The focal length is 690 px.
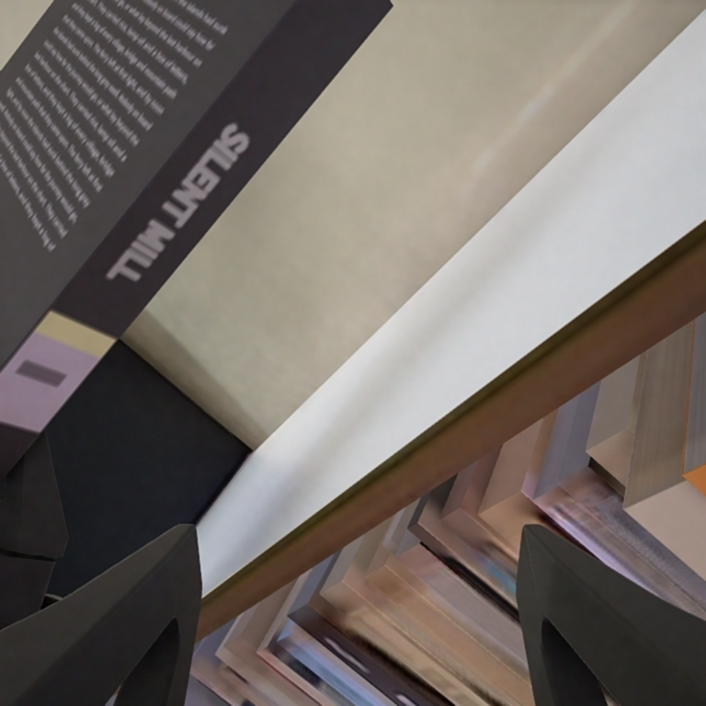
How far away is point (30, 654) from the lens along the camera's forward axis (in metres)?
0.06

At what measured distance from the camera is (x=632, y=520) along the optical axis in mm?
292

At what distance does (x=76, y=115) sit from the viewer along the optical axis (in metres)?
0.24

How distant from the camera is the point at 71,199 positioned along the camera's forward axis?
219 millimetres

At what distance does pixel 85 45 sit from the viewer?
0.25m

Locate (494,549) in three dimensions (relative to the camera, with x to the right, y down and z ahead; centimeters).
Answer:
(7.0, 9.7, 34.4)

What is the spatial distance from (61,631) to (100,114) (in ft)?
0.65

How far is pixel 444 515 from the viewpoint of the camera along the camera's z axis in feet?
1.14

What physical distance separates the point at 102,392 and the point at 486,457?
32.9cm

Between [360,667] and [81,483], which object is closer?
[360,667]

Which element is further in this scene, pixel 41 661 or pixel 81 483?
pixel 81 483

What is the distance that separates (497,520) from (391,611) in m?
0.13

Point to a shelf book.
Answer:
(324, 631)

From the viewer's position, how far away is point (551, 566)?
94 millimetres

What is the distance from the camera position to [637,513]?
23.4cm

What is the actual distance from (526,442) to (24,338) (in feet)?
0.79

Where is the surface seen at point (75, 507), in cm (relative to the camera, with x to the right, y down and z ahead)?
(-19.8, 11.0, 49.5)

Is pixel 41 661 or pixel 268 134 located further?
pixel 268 134
